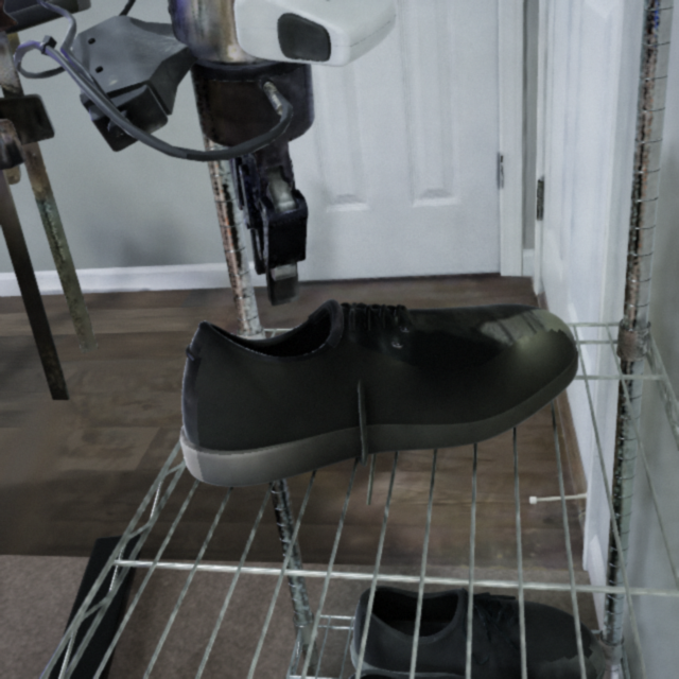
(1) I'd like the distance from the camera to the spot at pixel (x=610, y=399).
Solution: Approximately 3.4 feet.
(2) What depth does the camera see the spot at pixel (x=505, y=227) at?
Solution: Looks like 7.0 feet.
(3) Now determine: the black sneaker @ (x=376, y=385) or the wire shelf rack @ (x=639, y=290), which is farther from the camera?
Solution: The farther one is the wire shelf rack.
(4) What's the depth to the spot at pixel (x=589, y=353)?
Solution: That's 4.2 feet.
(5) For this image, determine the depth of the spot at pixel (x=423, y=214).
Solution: I'd say 7.1 feet.
